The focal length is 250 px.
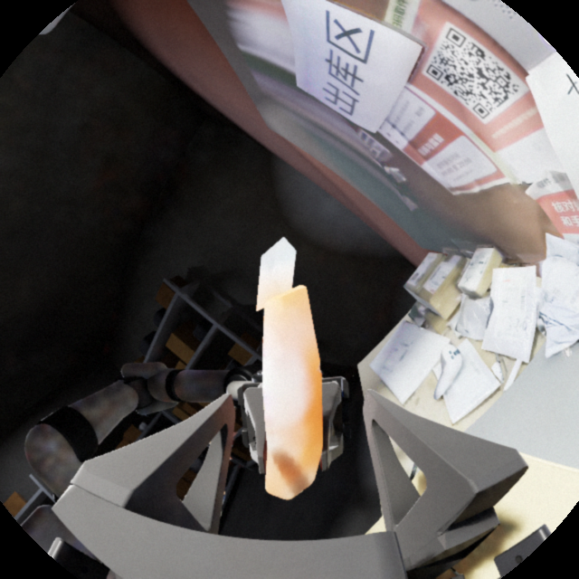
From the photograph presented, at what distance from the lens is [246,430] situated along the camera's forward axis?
20.5 cm

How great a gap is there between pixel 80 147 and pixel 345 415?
6.173 ft

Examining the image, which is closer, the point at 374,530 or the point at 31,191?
the point at 374,530

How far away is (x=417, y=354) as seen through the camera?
2.078 feet

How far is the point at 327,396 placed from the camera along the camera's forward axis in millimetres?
173

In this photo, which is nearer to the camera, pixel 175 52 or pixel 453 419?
pixel 453 419

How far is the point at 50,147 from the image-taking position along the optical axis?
76.5 cm

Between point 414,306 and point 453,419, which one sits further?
point 414,306

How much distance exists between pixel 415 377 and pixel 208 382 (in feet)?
1.712

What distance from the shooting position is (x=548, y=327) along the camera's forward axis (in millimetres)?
241

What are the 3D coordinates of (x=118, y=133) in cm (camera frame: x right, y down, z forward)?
(-119.4, -108.7, 118.3)

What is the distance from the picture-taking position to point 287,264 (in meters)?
0.138

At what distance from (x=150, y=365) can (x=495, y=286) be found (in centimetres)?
74.5

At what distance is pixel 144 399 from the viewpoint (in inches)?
15.78

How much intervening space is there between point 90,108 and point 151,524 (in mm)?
1798

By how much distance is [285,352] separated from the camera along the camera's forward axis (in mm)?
122

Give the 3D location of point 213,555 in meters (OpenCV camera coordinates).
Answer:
(-0.013, 0.044, 0.022)
